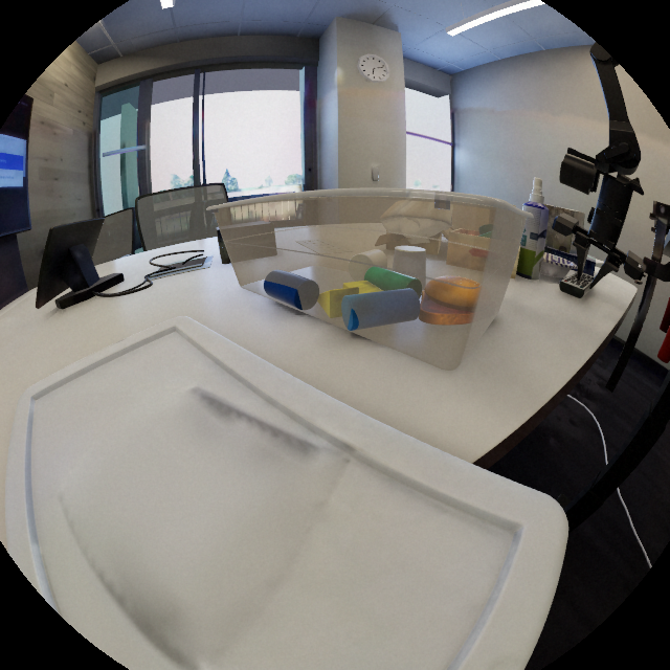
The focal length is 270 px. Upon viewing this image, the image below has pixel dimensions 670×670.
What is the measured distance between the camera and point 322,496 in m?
0.095

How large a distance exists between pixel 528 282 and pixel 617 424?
1.410 meters

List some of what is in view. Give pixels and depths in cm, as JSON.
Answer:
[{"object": "remote control", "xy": [572, 290], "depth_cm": 32.1}, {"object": "black tablet display", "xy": [64, 273], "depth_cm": 36.8}, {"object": "cylinder", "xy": [291, 296], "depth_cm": 25.1}, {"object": "translucent plastic storage bin", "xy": [443, 286], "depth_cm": 14.0}]

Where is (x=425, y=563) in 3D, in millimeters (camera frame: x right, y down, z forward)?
(31, 79, 66)

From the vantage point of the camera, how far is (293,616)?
0.169ft

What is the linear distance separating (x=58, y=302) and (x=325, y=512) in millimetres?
615

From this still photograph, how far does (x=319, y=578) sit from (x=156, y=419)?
0.122 m

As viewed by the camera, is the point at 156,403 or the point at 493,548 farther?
the point at 156,403

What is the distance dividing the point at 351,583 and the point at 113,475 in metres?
0.119

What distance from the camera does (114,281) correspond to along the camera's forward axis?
0.438m

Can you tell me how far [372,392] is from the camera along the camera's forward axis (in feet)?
0.526

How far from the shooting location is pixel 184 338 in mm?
213

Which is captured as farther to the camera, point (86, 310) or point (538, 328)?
point (86, 310)

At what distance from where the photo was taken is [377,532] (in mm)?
80

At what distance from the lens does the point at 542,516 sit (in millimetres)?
66

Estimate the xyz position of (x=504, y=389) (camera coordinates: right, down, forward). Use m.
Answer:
(0.112, 0.036, 0.153)

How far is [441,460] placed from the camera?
101 millimetres

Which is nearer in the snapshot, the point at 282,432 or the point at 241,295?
the point at 282,432
